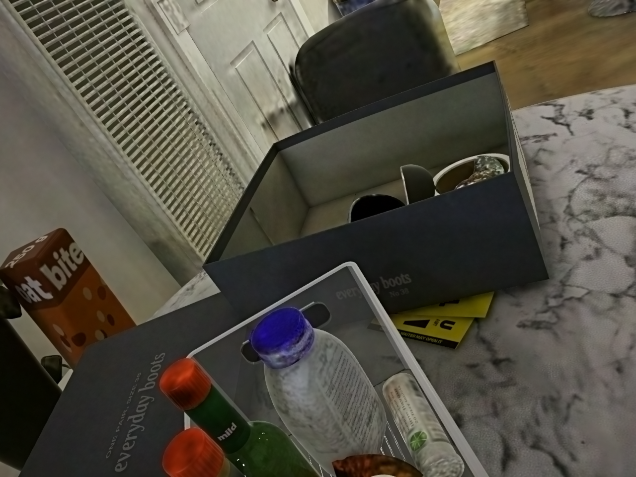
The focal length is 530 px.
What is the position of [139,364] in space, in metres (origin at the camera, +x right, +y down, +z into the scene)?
(-0.207, 0.146, 0.617)

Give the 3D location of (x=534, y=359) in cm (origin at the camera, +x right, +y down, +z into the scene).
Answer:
(17.0, 9.5, 41.7)

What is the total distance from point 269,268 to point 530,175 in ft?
1.053

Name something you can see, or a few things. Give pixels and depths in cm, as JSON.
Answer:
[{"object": "bottle", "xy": [307, 395], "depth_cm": 35.0}, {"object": "white tube", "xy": [426, 429], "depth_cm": 37.3}]

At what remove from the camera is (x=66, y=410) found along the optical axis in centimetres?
61.2

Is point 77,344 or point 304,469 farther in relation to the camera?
point 77,344

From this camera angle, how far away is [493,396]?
40.9 centimetres

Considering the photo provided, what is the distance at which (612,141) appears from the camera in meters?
0.585

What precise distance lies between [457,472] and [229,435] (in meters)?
0.161

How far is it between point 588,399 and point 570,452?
1.66 inches

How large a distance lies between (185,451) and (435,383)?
0.842ft

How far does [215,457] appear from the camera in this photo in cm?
24.7

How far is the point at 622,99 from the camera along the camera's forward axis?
64.0 centimetres

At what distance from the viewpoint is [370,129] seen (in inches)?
27.99

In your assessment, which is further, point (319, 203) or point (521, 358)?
point (319, 203)

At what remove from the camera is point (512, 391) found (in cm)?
40.4

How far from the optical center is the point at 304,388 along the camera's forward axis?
34.9cm

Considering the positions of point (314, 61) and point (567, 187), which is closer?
point (567, 187)
